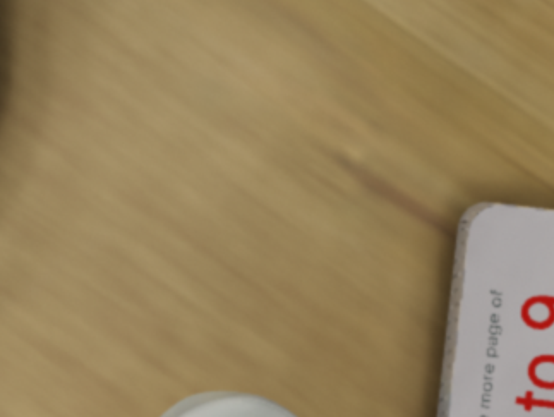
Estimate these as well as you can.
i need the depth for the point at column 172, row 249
The z-distance from the camera to the point at column 172, row 249 is 31.4 cm.
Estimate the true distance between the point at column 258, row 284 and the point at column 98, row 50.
The Euclidean distance from the point at column 258, row 284 to the point at column 98, row 50 measures 8.1 cm.
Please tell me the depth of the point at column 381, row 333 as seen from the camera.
Looking through the camera, the point at column 381, row 333 is about 32.0 cm away.
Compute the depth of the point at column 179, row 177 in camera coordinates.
The point at column 179, row 177 lies at roughly 31.3 cm from the camera.
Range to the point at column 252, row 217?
The picture puts the point at column 252, row 217 at a depth of 31.5 cm.
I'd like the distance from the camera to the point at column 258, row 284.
The z-distance from the camera to the point at column 258, row 284 is 31.7 cm.
